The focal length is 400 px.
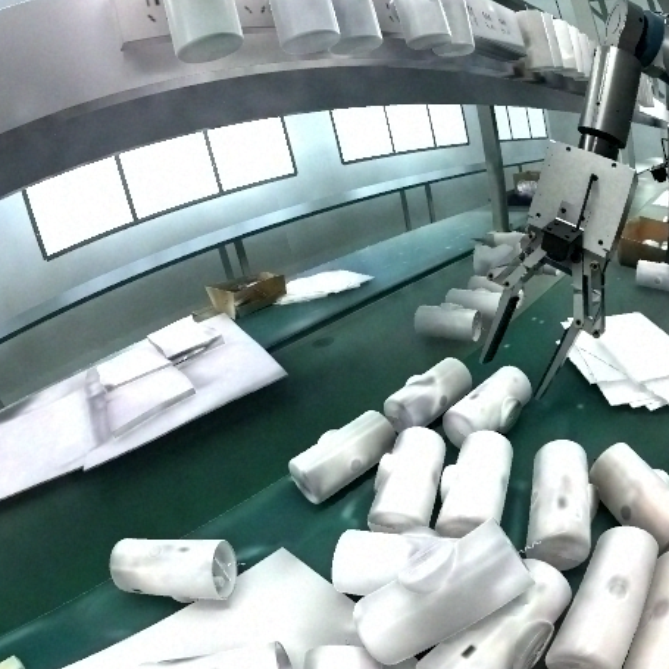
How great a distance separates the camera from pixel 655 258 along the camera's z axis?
0.594 metres

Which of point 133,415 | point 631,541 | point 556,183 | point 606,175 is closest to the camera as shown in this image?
point 631,541

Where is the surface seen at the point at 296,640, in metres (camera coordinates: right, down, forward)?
(-0.021, 0.199, 0.210)

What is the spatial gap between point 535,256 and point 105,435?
1.843 ft

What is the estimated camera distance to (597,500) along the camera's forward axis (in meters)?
0.227

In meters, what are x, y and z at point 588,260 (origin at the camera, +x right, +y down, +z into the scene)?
(0.217, -0.065, 0.295)

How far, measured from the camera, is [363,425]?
1.142ft

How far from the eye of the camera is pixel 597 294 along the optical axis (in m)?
0.291

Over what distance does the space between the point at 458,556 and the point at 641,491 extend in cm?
15.4

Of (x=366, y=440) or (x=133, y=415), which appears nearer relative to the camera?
(x=366, y=440)

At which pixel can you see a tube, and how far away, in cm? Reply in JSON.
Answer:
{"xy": [502, 403], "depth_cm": 34.5}

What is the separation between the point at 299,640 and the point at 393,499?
11.8 cm

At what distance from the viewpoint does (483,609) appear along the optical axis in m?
0.157

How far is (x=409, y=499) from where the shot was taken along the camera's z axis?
26.2 cm

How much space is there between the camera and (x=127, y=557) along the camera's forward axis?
0.781ft

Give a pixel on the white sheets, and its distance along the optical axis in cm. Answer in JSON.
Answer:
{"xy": [200, 368], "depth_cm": 61.9}

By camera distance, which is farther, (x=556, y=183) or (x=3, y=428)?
(x=3, y=428)

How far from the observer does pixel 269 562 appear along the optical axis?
0.902 feet

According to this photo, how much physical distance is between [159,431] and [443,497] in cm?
36.0
